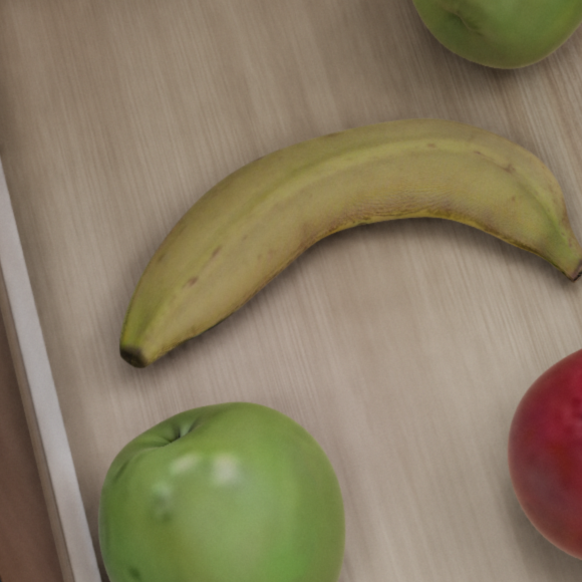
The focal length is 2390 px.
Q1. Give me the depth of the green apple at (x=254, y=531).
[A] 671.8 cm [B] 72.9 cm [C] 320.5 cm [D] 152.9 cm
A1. [B]

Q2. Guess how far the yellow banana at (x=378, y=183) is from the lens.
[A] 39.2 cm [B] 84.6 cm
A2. [B]

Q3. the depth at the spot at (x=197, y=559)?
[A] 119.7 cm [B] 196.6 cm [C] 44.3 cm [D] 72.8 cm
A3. [D]

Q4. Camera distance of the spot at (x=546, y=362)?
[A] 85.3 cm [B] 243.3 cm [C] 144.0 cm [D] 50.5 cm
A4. [A]

